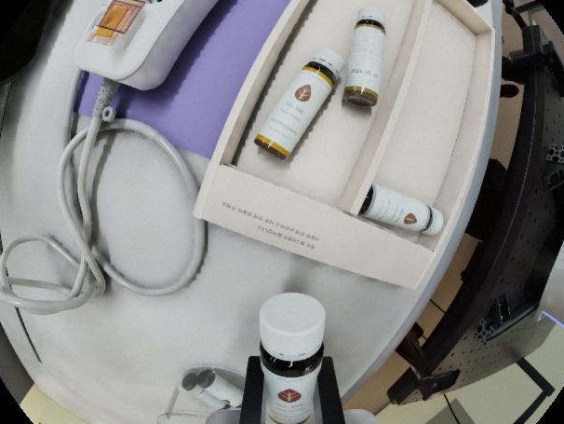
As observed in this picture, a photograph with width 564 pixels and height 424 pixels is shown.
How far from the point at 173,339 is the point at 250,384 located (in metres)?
0.178

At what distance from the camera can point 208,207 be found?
0.131m

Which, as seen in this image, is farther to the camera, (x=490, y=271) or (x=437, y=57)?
(x=490, y=271)

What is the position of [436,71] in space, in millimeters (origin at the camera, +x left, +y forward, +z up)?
(-136, 140, 124)

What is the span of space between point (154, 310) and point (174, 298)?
0.032 metres

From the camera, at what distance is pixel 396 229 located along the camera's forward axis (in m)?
0.172

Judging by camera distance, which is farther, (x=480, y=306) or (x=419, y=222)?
(x=480, y=306)

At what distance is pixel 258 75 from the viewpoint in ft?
0.376

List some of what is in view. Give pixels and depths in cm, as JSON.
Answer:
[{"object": "white power strip", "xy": [127, 43], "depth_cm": 8.8}, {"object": "coiled white cable", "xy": [77, 232], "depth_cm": 12.8}, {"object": "bottle", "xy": [295, 399], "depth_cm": 6.8}]

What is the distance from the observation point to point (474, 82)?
13.7 centimetres

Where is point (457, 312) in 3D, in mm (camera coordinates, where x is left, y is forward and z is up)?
(-234, 219, -135)

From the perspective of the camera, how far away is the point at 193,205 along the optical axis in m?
0.150

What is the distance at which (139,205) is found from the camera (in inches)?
6.19

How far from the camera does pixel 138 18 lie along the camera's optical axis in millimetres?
84

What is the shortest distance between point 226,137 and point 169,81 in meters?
0.075

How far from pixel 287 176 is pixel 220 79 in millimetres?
85

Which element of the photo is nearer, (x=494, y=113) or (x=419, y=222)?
(x=419, y=222)

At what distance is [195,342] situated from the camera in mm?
195
